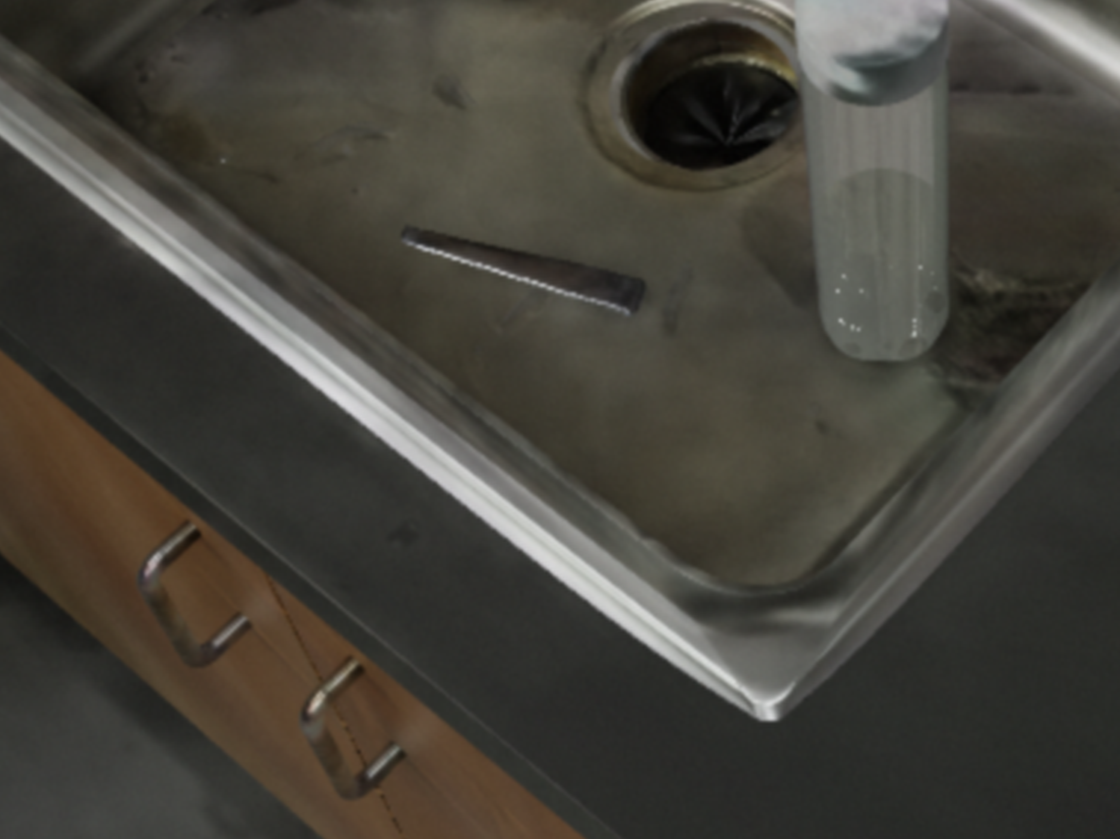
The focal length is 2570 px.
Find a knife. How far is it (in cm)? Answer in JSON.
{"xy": [601, 285], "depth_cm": 113.1}
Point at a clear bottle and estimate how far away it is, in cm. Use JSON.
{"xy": [902, 158], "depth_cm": 98.2}
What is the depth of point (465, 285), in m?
1.13
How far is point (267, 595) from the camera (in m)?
1.16
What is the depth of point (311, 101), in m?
1.19
